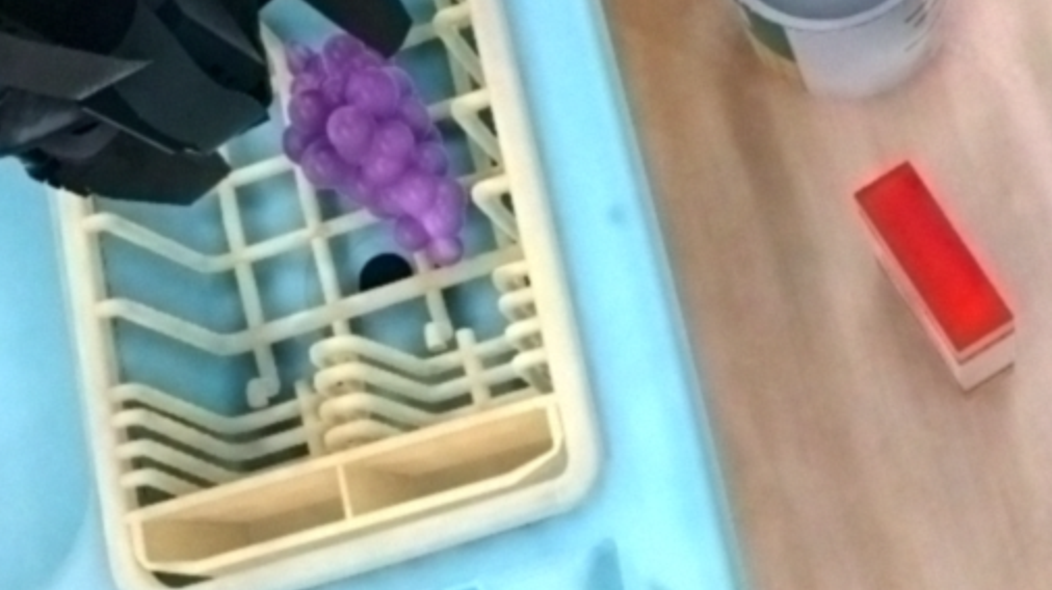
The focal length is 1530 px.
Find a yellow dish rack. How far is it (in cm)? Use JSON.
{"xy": [331, 501], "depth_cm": 41.4}
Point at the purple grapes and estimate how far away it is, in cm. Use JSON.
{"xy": [391, 136], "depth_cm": 41.0}
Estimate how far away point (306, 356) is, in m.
0.446
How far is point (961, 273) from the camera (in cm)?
36.9
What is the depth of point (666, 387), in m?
0.366
